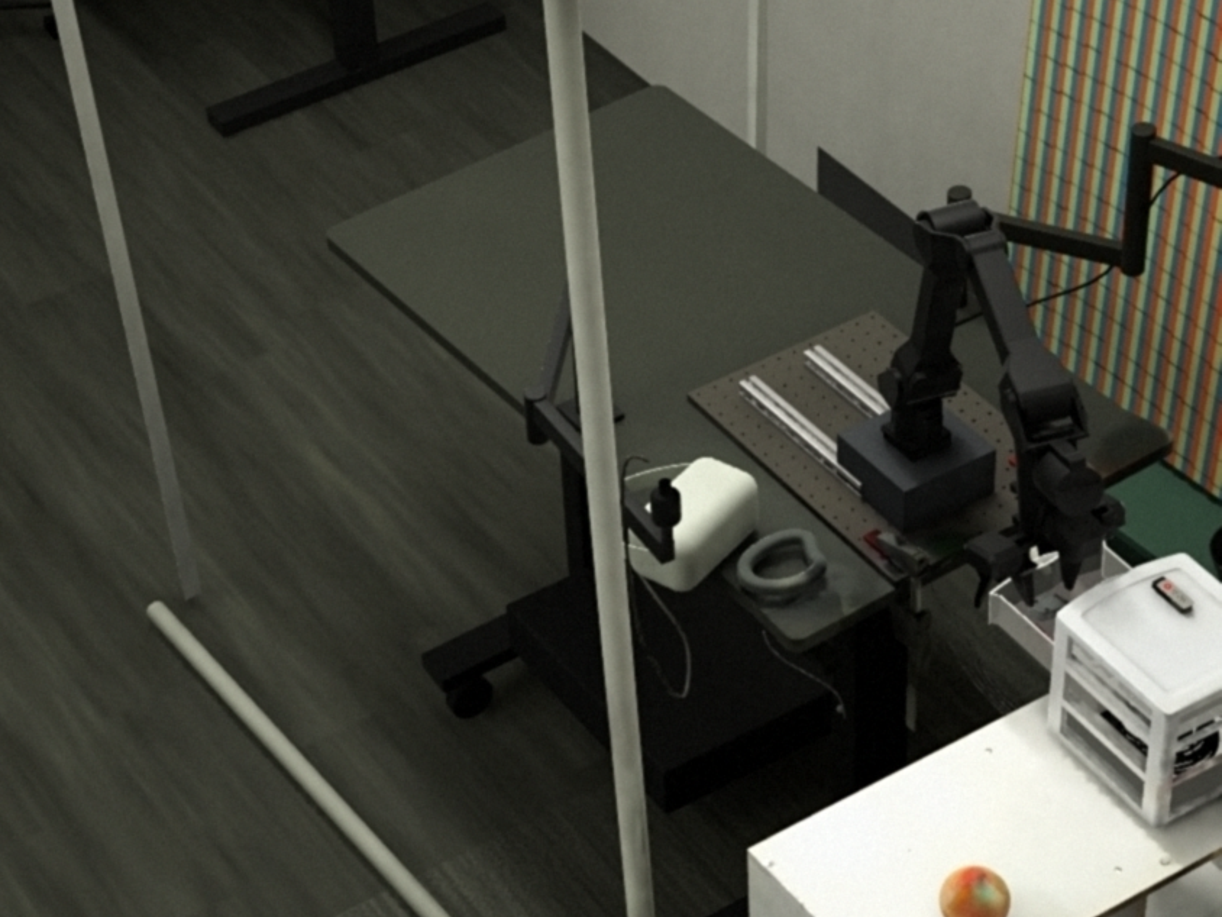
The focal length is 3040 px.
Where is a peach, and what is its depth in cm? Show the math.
Location: (970, 887)
Endpoints: (938, 899), (1010, 899)
Size in the image = 1010 - 938 = 72 px
Actual size: about 7.5 cm
Distance from the camera = focal length * actual size / size in the image = 3040 * 7.5 / 72 = 316.7 cm
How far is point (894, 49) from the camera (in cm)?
514.7
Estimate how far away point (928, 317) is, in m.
3.549
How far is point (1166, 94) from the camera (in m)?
4.388
